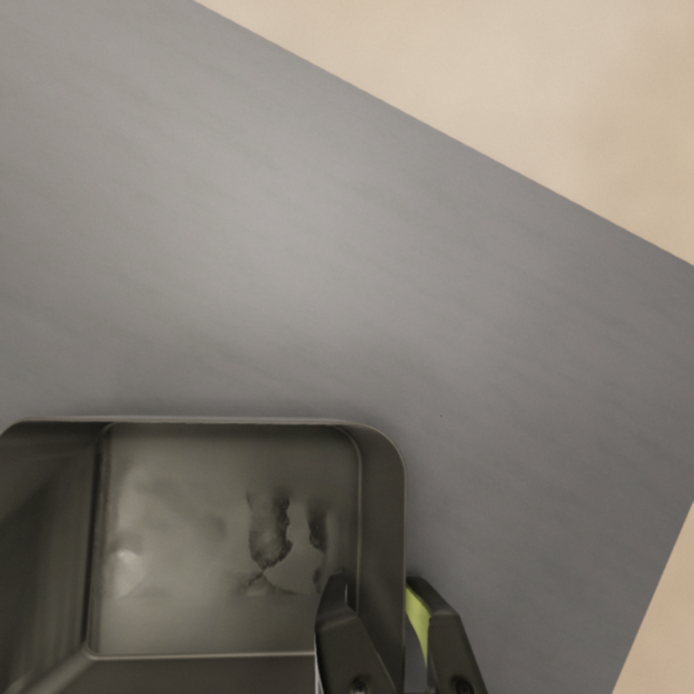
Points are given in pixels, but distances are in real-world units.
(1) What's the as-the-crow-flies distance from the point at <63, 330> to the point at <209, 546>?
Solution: The segment joining the point at <63, 330> and the point at <209, 546> has a length of 11.2 centimeters.
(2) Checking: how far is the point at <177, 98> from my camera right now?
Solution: The point at <177, 98> appears at a camera distance of 14.8 centimeters.
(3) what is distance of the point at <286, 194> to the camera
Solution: The depth of the point at <286, 194> is 14.9 centimeters.
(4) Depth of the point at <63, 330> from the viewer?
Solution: From where the picture was taken, the point at <63, 330> is about 14.2 centimeters away.
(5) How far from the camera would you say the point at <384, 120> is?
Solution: The point at <384, 120> has a depth from the camera of 15.3 centimeters.
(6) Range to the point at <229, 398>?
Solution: In this image, the depth of the point at <229, 398> is roughly 14.4 centimeters.
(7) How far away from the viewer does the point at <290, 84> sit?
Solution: The picture puts the point at <290, 84> at a depth of 15.1 centimeters.
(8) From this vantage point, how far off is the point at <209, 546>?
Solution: The distance from the camera to the point at <209, 546> comes out to 13.9 centimeters.
